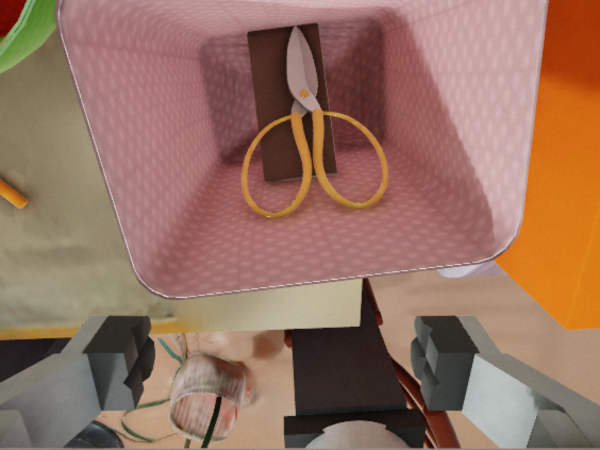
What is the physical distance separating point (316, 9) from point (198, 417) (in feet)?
4.835

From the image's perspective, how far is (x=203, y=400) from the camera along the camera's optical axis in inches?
59.94

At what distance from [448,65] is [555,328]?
156.0 cm

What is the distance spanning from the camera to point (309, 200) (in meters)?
0.349

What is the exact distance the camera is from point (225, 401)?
1.540m

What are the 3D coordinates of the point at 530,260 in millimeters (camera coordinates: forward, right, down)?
(389, 218, 33)

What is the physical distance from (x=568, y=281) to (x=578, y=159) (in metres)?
0.100

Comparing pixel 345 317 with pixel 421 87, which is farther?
pixel 345 317

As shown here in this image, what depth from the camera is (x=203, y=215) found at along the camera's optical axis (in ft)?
1.112

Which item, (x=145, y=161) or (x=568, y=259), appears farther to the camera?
(x=568, y=259)

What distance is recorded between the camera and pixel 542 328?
1507mm

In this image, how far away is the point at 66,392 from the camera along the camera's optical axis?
8.7 centimetres

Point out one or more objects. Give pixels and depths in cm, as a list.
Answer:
- gold handled scissors (300, 54): 38.2 cm
- small woven basket (193, 414): 145.3 cm

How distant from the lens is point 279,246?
11.30 inches

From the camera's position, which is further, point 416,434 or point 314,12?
point 416,434

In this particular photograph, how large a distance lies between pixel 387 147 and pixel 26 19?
1.063 ft

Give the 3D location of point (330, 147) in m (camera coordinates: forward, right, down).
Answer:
(0.391, 0.029, -0.075)

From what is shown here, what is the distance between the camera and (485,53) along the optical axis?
244 millimetres
